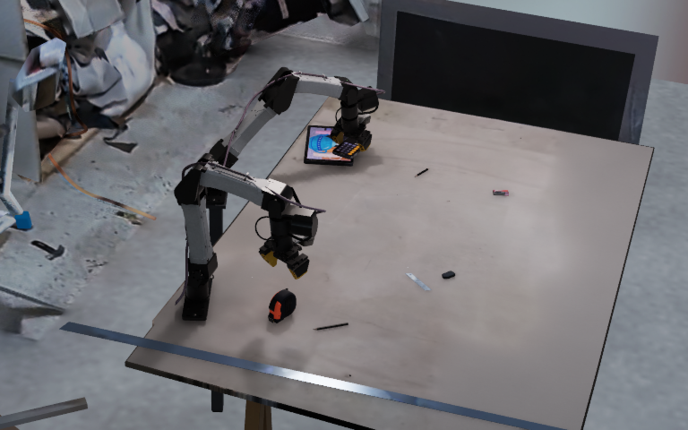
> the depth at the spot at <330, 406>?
3.26 m.
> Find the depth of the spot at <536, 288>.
3.75 m.
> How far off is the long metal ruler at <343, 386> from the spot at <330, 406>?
0.09 m.
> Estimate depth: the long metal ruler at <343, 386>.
3.33 m.
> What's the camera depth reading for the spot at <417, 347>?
3.49 m.
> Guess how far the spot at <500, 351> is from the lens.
3.49 m.
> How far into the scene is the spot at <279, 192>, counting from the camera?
3.33 m.
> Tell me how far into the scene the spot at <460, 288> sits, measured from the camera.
3.74 m.
